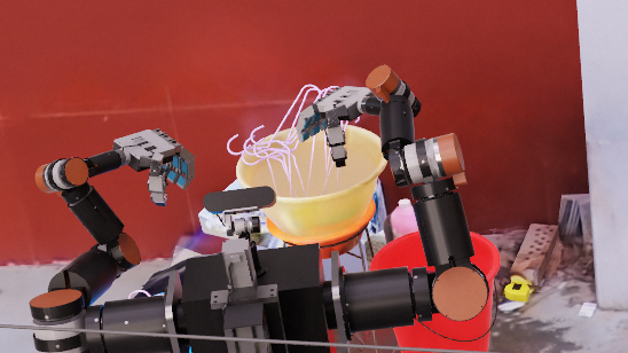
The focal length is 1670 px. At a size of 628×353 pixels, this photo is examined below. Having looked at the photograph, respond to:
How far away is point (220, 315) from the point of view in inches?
137.76

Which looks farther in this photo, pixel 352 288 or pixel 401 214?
pixel 401 214

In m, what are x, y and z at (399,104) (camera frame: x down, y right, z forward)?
(-0.161, 0.192, 3.750)

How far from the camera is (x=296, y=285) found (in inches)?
142.35

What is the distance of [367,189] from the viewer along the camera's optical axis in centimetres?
420.8

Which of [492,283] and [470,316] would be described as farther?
[492,283]

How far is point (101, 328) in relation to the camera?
372.9 centimetres

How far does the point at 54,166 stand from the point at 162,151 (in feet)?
0.87

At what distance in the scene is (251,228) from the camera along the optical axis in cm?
361.8

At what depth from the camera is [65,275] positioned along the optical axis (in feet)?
12.60

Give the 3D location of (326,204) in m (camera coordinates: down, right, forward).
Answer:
(0.070, 0.030, 4.149)

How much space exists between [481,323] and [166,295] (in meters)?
0.97

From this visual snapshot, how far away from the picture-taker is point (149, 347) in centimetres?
371.4

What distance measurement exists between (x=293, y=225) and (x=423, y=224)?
672 mm

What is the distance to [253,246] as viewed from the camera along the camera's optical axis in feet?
11.97

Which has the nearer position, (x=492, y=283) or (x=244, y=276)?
(x=244, y=276)

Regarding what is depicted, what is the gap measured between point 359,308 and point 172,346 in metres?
0.42
